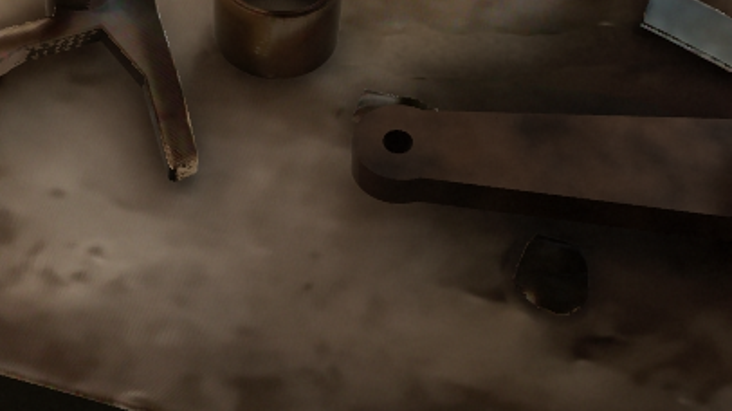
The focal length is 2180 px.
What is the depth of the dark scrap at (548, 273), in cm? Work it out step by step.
Real size ≈ 3.2 cm
Edges: (517, 263), (589, 287)
Size in the image = √((589 − 517)² + (287 − 263)²) = 76 px
Distance from the camera = focal length × real size / size in the image = 2180 × 3.2 / 76 = 91.8 cm
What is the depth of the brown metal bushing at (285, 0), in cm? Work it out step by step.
Real size ≈ 5.9 cm
Edges: (212, 0), (342, 0)
Size in the image = 342 − 212 = 130 px
Distance from the camera = focal length × real size / size in the image = 2180 × 5.9 / 130 = 98.9 cm
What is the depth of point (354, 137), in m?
0.937
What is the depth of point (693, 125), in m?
0.940
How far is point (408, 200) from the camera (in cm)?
93.5
